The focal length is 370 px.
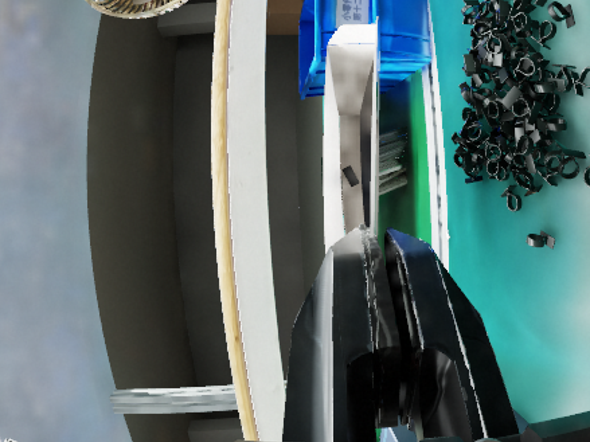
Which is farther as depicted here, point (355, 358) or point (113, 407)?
point (113, 407)

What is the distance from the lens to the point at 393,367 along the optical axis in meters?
0.054

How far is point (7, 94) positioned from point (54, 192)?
199 millimetres

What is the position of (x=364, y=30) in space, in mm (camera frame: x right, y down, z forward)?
(18, -55, 96)

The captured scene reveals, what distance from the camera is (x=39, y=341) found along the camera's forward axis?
454 mm

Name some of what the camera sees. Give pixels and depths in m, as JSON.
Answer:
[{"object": "open carton", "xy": [355, 97], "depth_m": 0.196}]

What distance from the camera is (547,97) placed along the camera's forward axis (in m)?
0.183

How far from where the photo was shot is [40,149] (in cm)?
50.5

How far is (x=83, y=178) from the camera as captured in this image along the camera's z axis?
670mm

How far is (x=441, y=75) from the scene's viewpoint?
328 millimetres

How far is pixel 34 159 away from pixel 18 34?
19.4 centimetres

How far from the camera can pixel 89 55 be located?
654 mm

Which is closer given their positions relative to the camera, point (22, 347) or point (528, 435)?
point (528, 435)

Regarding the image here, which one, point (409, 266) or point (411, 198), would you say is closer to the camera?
point (409, 266)

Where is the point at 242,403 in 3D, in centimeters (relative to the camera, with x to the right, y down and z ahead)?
(-6.4, 19.9, 37.3)

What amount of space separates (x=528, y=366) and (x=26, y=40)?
0.729 metres

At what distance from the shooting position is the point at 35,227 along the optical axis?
1.597ft

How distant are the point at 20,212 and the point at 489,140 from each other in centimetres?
58.6
